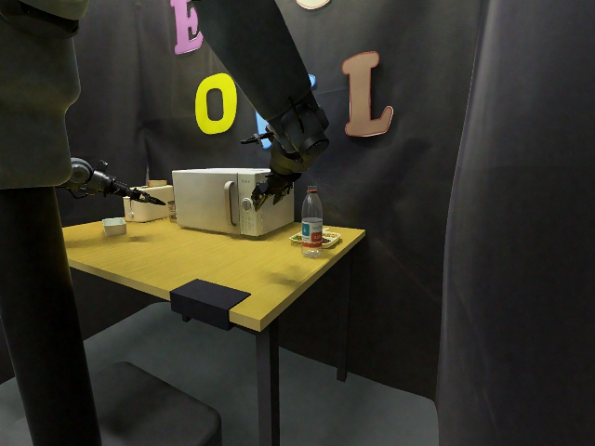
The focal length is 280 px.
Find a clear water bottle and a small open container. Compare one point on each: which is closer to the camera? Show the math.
Clear water bottle: pixel (309, 223), depth ≈ 84.3 cm
Small open container: pixel (119, 226), depth ≈ 110.3 cm
Depths: 84.3 < 110.3
Answer: clear water bottle
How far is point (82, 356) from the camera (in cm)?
70.3
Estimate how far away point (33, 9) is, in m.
0.41
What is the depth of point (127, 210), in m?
1.33
